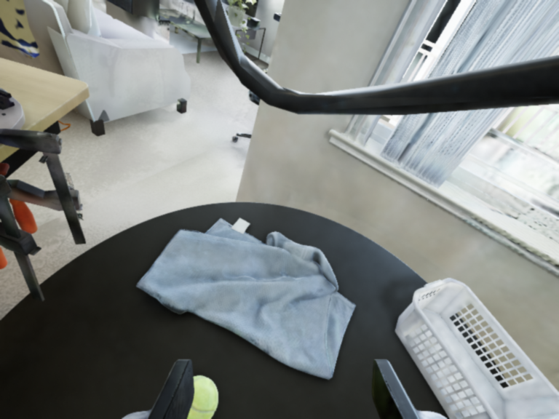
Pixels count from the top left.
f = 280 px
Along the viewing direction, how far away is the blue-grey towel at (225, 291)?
Estimated at 59.3 cm.
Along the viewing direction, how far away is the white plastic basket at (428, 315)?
Estimated at 72.6 cm.
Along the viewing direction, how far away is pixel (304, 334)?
Estimated at 58.3 cm.
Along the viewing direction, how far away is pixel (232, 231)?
Estimated at 73.3 cm.
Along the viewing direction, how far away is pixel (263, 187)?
Estimated at 140.5 cm.
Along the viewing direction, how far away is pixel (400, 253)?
Estimated at 117.3 cm.
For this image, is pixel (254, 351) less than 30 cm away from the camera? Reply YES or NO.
NO
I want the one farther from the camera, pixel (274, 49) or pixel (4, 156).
That would be pixel (274, 49).
